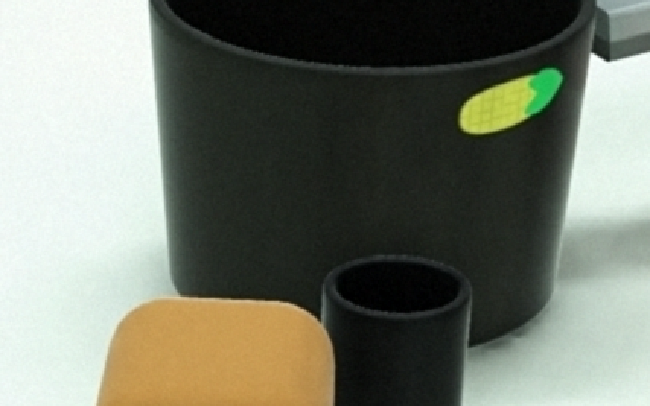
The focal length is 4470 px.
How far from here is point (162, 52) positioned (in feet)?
3.095

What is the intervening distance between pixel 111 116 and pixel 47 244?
0.075 m

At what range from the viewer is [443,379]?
884 millimetres

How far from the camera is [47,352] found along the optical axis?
94.8 centimetres

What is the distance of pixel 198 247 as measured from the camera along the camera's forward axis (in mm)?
953

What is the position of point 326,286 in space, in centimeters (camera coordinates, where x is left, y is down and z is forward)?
(0.0, 1.7, 88.6)

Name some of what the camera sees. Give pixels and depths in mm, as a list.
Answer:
- black pot (434, 126): 920 mm
- toy loaf (184, 397): 823 mm
- black beaker (416, 368): 879 mm

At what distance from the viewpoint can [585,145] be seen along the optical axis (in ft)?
3.469

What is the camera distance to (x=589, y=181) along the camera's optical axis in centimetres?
103.8

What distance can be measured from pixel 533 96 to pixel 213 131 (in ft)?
0.220

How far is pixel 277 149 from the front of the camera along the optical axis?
0.926 meters

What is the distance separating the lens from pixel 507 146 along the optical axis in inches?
36.65

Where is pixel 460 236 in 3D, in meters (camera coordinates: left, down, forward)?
(-0.028, 0.007, 0.936)
